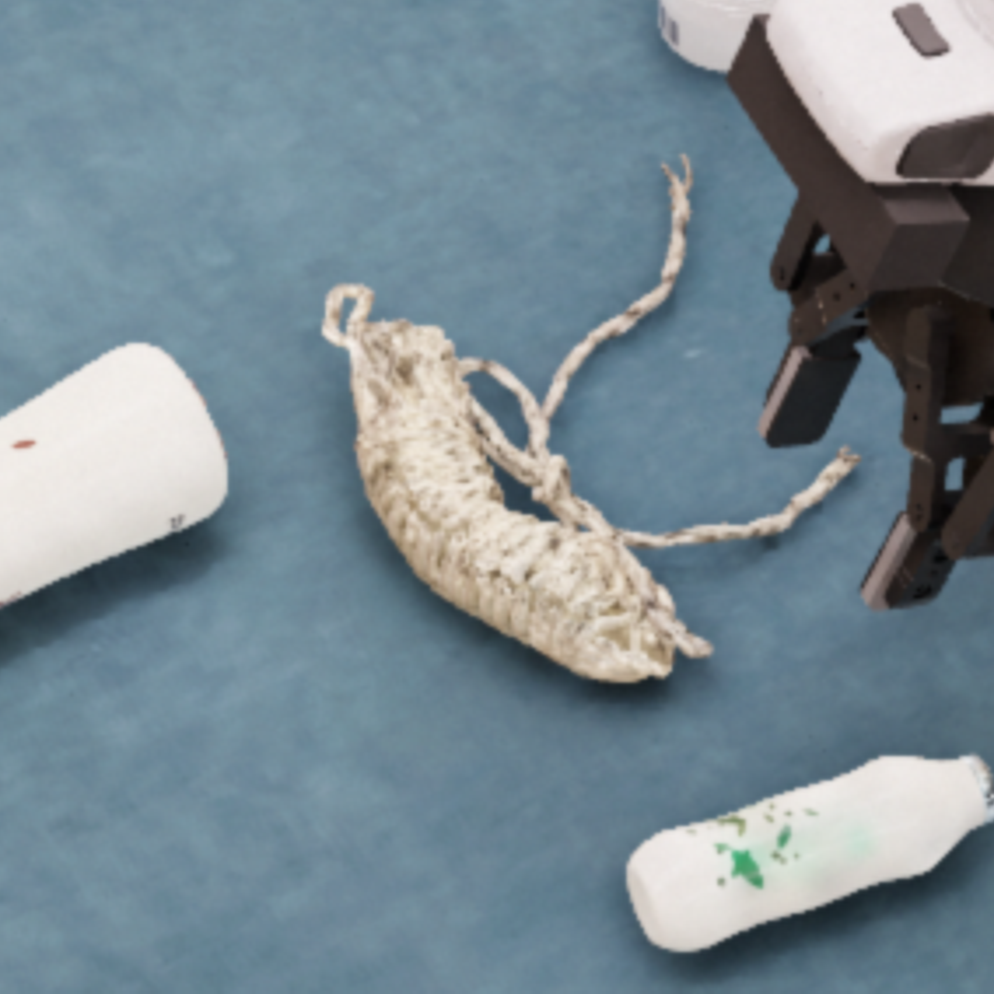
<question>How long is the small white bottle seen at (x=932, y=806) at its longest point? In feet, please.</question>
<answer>0.4 feet.</answer>
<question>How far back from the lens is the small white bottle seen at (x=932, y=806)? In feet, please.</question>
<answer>4.8 feet.</answer>
